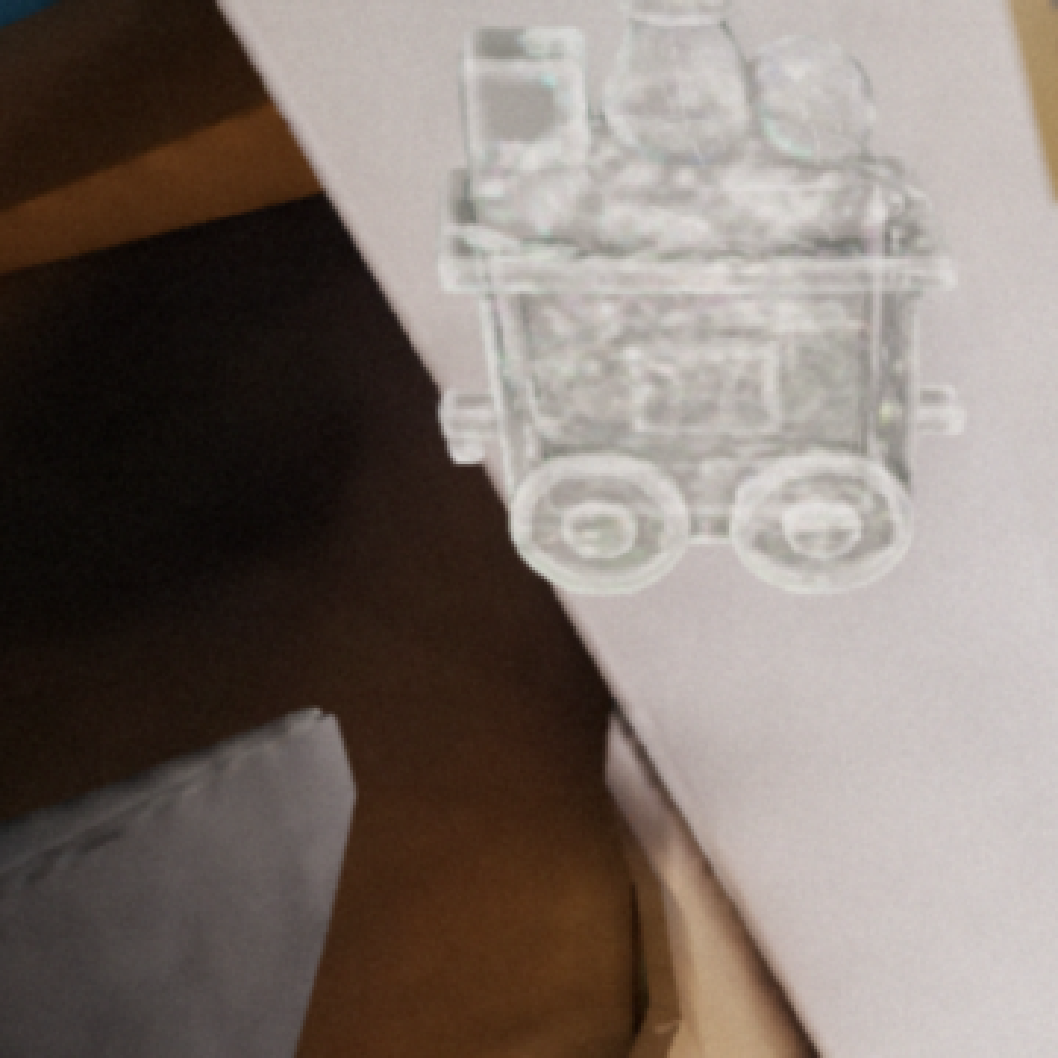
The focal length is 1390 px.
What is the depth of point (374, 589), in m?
0.30
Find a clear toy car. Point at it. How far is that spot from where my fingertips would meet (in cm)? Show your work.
Where the fingertips would meet: at (743, 748), depth ≈ 11.9 cm
Clear toy car: at (756, 218), depth ≈ 15.2 cm
Forward = object depth - fingertip depth = 15.2 - 11.9 = 3.3 cm
Right of the fingertips ≈ 0.3 cm
Down from the fingertips ≈ -5.3 cm
Total distance = √(forward² + right² + down²) = √(3.3² + 0.3² + (-5.3)²) = 6.3 cm
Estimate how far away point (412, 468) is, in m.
0.34
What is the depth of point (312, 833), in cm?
10.8
